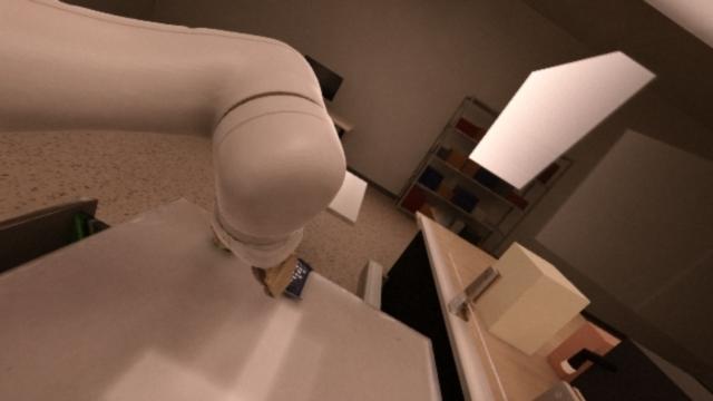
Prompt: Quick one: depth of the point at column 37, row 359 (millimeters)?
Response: 275 millimetres

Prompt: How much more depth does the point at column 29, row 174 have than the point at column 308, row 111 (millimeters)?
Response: 1323 millimetres

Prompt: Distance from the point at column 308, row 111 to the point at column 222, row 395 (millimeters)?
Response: 349 millimetres

